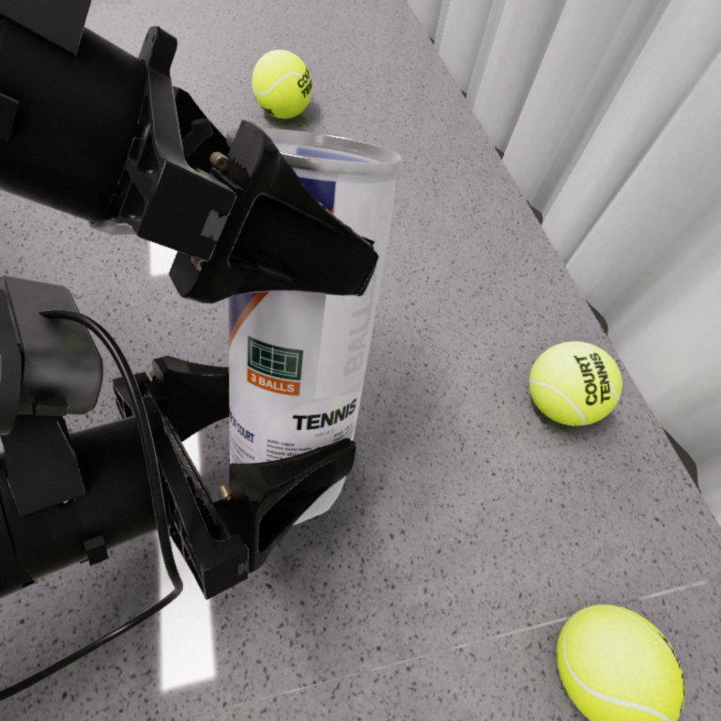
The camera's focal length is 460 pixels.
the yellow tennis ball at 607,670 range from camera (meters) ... 0.25
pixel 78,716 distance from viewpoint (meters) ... 0.27
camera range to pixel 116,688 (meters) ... 0.28
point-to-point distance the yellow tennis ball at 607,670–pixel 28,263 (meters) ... 0.54
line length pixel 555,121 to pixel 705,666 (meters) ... 0.47
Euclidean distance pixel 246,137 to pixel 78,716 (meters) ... 0.34
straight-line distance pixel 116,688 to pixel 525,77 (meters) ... 0.64
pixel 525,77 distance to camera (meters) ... 0.50
